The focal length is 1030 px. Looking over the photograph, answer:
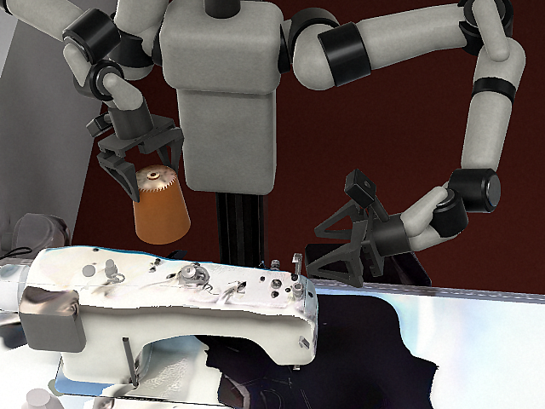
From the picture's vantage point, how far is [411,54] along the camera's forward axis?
5.247ft

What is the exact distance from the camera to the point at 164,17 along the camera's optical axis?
1.697 metres

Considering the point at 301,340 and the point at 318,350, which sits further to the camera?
the point at 318,350

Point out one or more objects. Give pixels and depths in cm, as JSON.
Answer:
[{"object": "brown thread cone", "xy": [164, 211], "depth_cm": 154.8}]

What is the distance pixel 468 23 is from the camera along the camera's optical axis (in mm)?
1564

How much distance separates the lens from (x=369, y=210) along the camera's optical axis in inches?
59.35

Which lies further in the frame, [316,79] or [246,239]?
[246,239]

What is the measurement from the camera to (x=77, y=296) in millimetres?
1625

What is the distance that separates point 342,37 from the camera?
1.583 m

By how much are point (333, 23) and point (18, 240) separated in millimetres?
911

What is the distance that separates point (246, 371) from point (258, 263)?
21.36 inches

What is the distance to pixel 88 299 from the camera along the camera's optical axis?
63.91 inches

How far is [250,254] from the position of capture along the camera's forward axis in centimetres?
230.0

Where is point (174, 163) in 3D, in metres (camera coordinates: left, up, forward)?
(0.148, 0.063, 1.560)

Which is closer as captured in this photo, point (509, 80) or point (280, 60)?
point (509, 80)

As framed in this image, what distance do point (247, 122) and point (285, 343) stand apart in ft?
1.342

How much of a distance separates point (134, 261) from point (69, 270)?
0.106m

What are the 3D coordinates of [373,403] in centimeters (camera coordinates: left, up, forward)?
(-17.0, -33.6, 173.4)
